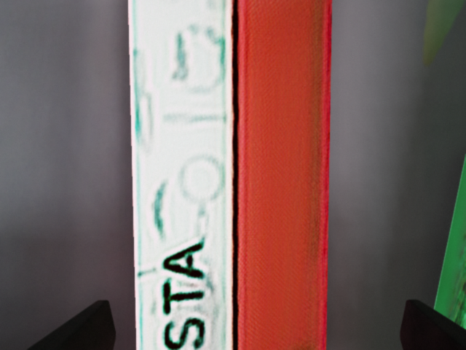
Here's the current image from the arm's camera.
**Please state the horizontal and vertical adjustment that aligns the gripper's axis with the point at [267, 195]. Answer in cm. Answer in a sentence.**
Aligning the claw with the point at [267, 195] in the gripper frame takes 0.4 cm to the right and 2.5 cm up.

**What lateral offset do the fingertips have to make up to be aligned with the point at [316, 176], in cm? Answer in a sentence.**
Measured sideways from the fingers, the position of the point at [316, 176] is 2.0 cm to the right.

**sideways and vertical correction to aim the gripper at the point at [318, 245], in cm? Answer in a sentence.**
The gripper is lined up with the point at [318, 245] once it moves 2.1 cm to the right and 0.8 cm up.

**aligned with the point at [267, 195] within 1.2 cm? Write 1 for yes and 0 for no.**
0

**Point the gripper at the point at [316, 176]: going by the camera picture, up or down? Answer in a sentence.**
To point right at the point at [316, 176], the image-frame shift for the gripper is up.

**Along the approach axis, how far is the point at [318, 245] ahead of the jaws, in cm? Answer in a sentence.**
Looking down the gripper's axis, the fingertips are behind the point at [318, 245] by 2.4 cm.

